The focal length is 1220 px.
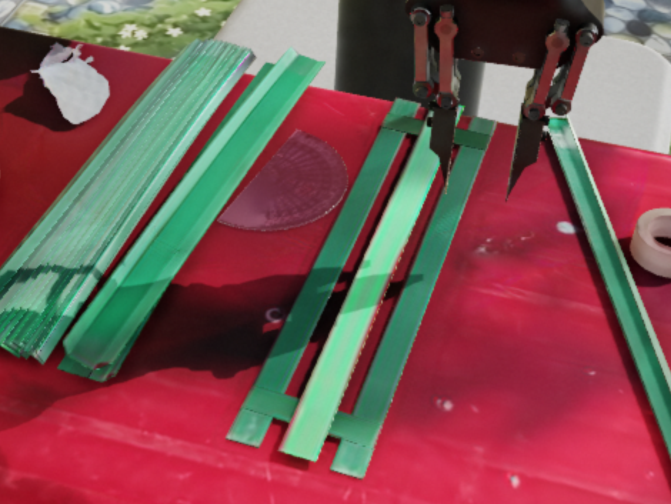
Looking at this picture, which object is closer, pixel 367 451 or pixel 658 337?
pixel 367 451

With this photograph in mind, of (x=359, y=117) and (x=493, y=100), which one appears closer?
(x=359, y=117)

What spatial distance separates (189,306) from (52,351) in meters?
0.075

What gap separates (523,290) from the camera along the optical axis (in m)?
0.670

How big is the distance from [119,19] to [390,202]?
1156mm

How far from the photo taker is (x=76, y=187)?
70.5cm

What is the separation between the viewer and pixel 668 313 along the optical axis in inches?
26.06

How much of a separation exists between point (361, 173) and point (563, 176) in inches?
4.87

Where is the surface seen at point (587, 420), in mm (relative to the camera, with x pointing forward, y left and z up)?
(603, -124, -83)

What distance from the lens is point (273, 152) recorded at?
751 mm

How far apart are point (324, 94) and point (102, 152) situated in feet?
0.510

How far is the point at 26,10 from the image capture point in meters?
1.774

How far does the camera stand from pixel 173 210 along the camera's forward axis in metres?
0.698

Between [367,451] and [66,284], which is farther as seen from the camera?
[66,284]

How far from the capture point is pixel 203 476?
1.858ft

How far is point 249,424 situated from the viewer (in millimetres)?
588

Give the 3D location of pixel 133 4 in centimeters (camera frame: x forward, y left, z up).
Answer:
(180.2, 29.8, 36.4)
